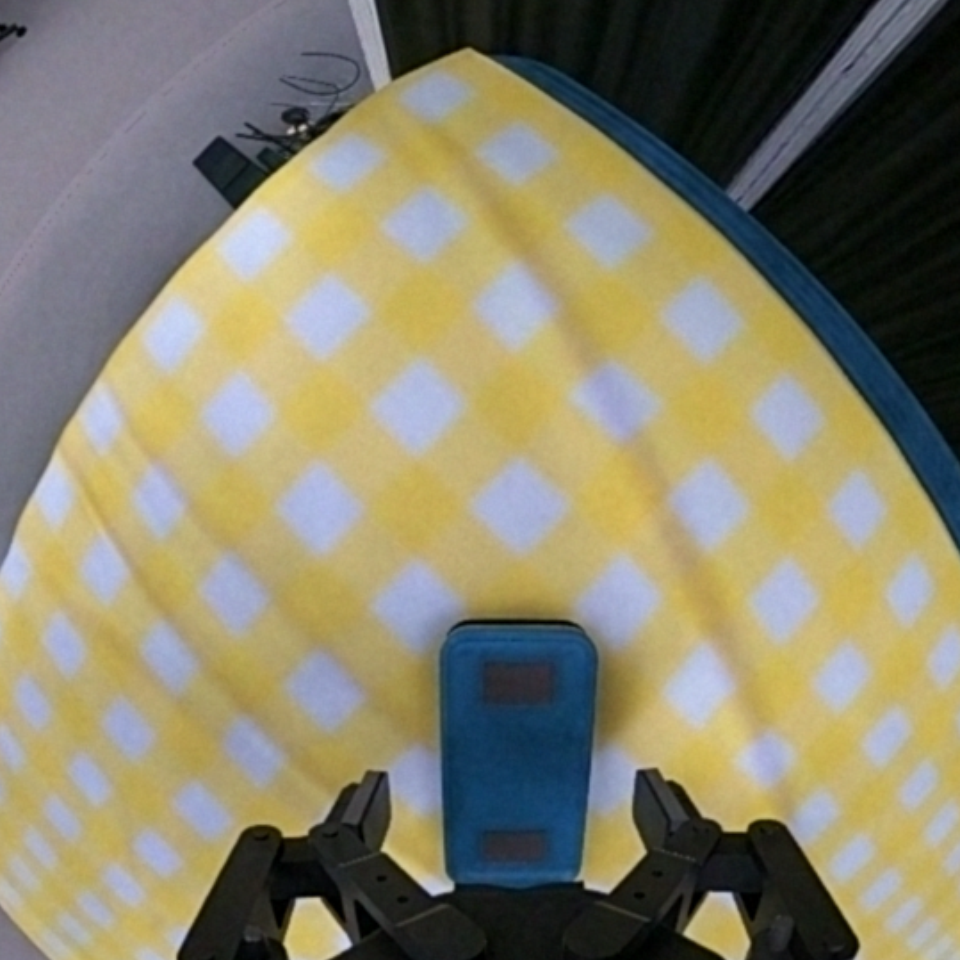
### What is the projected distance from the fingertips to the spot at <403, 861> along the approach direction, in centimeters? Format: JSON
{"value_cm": 2.9}

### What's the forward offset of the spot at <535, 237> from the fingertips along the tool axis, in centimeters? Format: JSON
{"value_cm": 2.7}

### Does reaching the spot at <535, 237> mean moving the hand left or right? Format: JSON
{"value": "right"}

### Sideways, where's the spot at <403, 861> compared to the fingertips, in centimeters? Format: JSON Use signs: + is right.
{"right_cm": -4.8}

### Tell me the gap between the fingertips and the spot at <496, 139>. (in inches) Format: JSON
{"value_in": 10.4}

